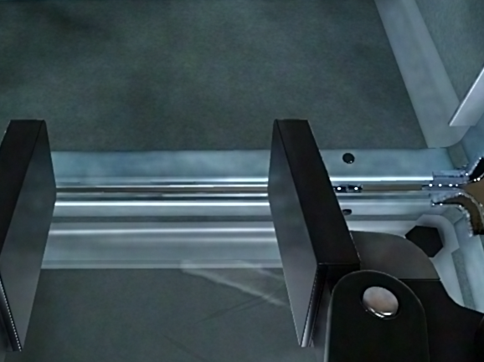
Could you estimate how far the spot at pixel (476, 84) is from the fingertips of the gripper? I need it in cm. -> 12 cm
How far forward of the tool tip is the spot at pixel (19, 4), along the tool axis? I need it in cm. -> 16 cm
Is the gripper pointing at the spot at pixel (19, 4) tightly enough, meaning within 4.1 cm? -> no
